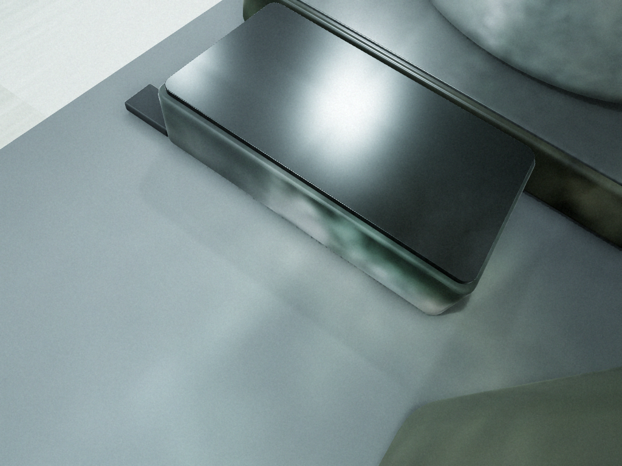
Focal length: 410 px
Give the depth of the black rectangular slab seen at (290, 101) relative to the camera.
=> 126 millimetres
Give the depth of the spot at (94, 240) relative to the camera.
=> 122 millimetres
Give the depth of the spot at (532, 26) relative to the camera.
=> 133 millimetres
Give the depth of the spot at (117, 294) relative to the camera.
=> 115 millimetres
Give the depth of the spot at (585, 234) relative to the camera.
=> 151 millimetres
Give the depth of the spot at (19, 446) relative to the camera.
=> 96 millimetres
